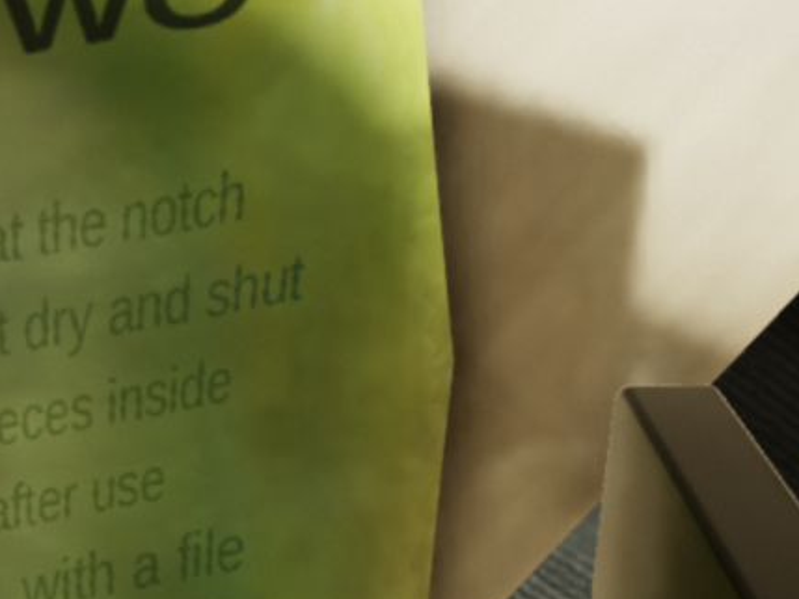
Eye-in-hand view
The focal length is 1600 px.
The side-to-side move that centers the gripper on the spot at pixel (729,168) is 0.051 metres right.
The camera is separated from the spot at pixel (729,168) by 0.138 metres.
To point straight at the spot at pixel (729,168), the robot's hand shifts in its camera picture up.
